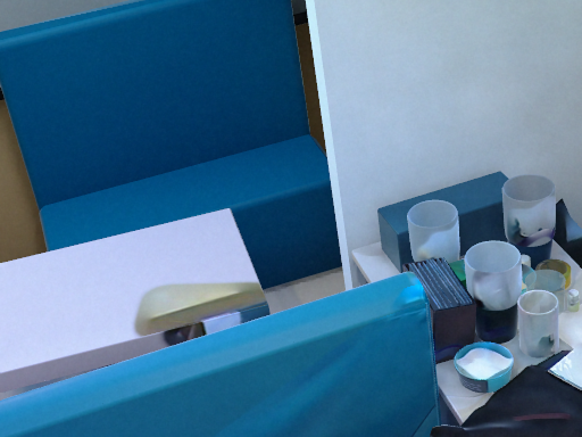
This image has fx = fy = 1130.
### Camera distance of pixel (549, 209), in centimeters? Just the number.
313

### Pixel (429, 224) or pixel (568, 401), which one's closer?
pixel (568, 401)

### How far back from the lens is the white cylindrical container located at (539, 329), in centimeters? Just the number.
287

